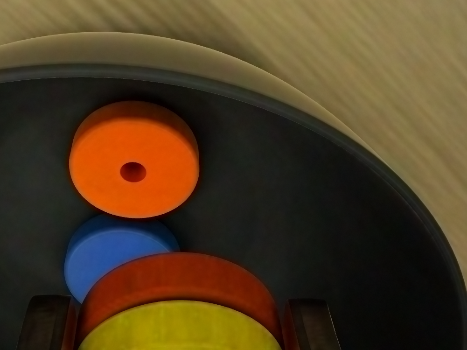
the orange circle at (130,179) left or right of hand ... left
camera depth of the orange circle at (130,179) ... 0.18 metres
